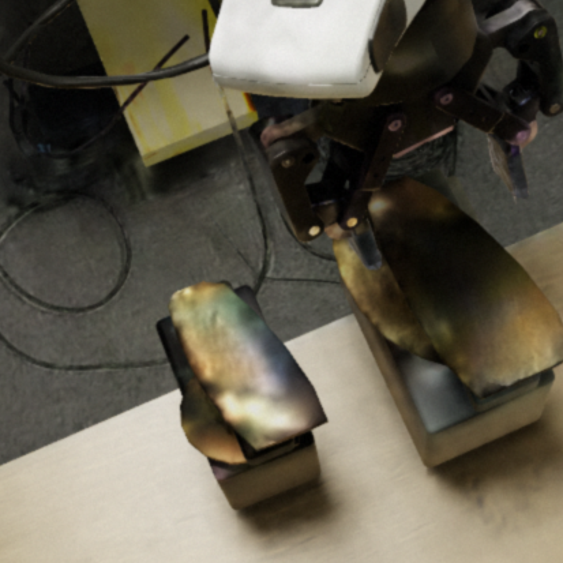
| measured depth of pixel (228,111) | 181.5 centimeters. |
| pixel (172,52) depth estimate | 184.6 centimeters. |
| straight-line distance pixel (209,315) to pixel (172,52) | 106.8 centimeters. |
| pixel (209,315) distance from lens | 81.7 centimeters. |
